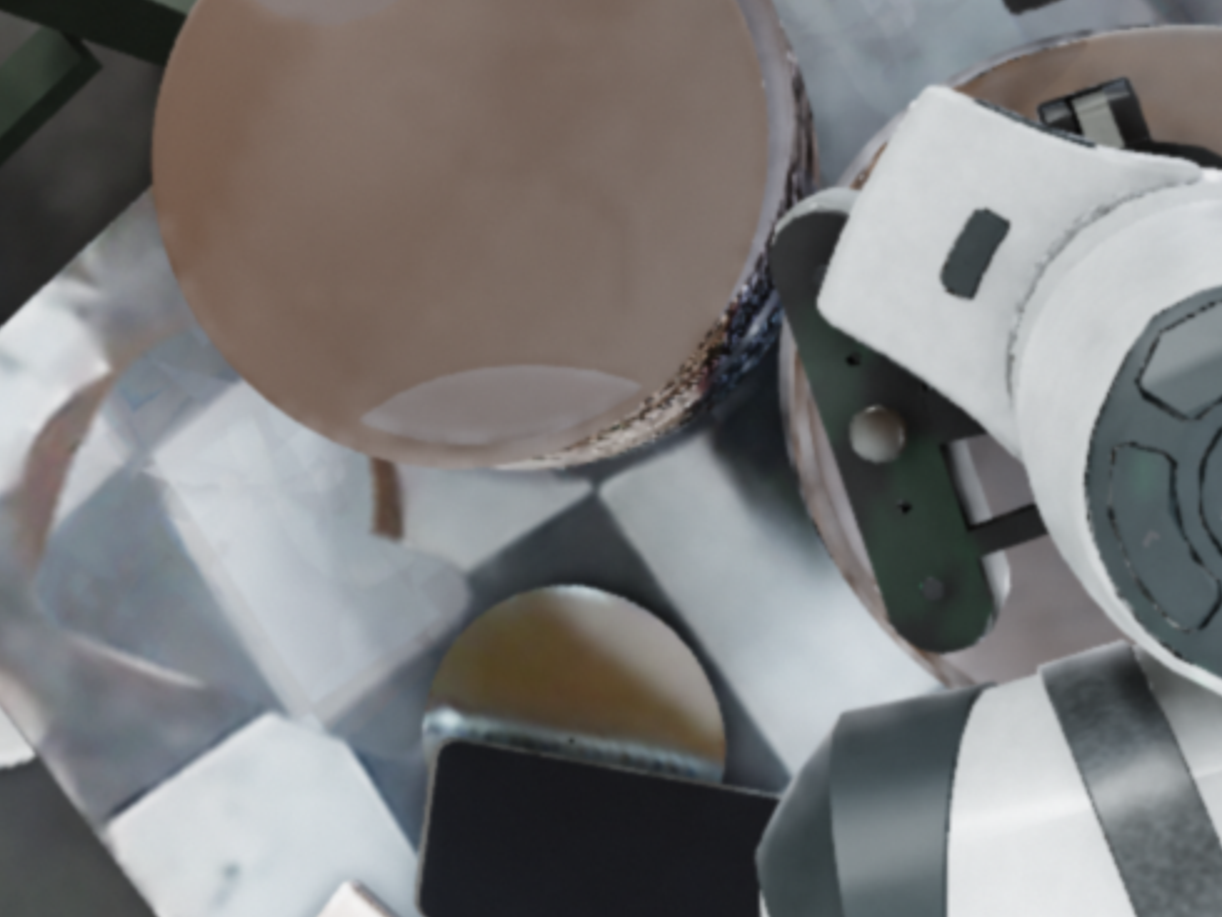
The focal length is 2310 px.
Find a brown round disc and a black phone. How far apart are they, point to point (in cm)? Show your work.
Brown round disc: pixel (546, 111), depth ≈ 83.8 cm
Black phone: pixel (533, 810), depth ≈ 92.2 cm
Difference in the image plane ≈ 27.6 cm
Depth difference = 92.2 − 83.8 = 8.4 cm
Total distance = √(difference in the image plane² + depth difference²) = √(27.6² + 8.4²) = 28.8 cm
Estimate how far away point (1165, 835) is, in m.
0.434
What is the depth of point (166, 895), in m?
0.974
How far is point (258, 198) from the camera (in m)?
0.866
